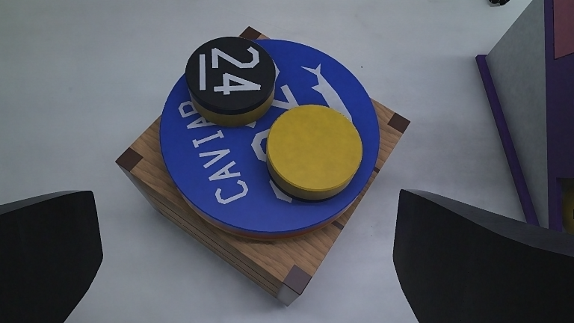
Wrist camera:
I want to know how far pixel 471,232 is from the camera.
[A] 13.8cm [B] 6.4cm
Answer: [B]
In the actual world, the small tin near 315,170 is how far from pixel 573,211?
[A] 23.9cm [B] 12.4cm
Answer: [A]
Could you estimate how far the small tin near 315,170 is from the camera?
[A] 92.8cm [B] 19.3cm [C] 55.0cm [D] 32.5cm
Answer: [B]
